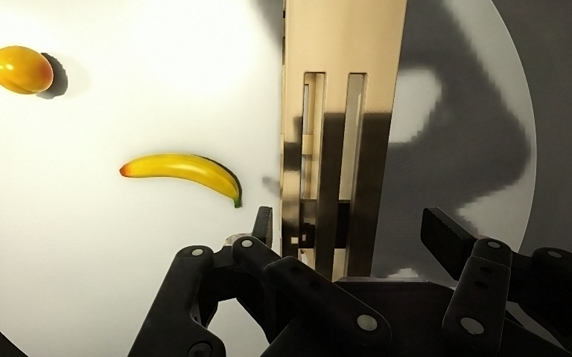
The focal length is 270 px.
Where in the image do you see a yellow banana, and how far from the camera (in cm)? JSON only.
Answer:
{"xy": [147, 163], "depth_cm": 39.2}

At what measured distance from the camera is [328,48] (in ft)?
0.406

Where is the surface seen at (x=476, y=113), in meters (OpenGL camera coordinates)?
(0.286, 0.098, -0.412)

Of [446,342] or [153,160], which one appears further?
[153,160]

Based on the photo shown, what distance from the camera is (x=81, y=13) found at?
362 mm

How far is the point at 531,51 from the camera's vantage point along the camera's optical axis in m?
0.710

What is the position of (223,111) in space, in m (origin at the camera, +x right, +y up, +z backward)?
(-0.093, 0.098, -0.404)

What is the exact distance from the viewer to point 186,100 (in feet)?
1.306

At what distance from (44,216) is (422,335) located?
575mm

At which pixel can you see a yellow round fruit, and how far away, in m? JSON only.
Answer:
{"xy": [21, 67], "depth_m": 0.334}

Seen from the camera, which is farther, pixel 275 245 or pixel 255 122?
pixel 275 245

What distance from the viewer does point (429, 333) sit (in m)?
0.073

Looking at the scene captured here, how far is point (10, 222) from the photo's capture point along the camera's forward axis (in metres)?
0.452

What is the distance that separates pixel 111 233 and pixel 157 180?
0.430 feet

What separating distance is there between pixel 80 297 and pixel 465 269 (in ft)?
2.052

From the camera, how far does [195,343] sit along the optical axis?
6.8 cm

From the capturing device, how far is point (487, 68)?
393 millimetres

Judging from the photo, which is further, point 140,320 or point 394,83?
point 140,320

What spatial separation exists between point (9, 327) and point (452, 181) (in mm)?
844
